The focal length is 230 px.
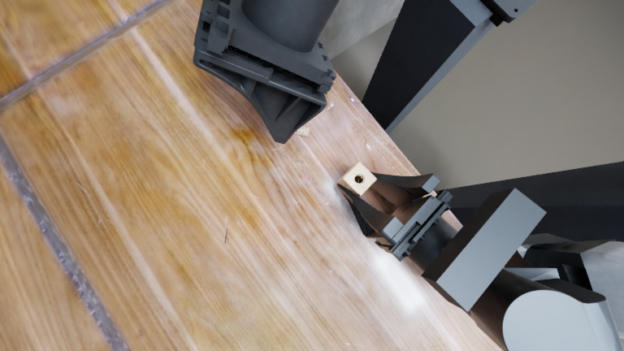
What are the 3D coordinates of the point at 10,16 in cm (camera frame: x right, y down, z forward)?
(-50.6, -26.7, 38.8)

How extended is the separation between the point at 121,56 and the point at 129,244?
0.298 meters

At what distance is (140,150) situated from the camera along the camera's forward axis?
1.149 ft

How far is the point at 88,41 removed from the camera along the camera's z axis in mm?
379

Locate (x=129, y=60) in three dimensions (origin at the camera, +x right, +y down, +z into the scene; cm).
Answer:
(-29.4, -18.5, 37.3)

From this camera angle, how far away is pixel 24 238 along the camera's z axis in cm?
33.3

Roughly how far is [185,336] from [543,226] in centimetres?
72.8

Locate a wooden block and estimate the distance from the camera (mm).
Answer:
(350,179), 275 mm

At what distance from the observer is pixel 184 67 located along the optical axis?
0.369 m

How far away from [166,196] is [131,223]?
0.062m

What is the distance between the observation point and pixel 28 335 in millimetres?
314

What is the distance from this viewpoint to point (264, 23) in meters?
0.145

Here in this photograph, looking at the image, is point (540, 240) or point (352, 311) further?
point (352, 311)

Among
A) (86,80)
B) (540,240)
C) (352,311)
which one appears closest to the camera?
(540,240)

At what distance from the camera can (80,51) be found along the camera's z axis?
37.6 cm

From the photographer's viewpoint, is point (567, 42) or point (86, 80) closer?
point (86, 80)

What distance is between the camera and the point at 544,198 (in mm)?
505

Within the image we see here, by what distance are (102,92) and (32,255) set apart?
25.7 centimetres
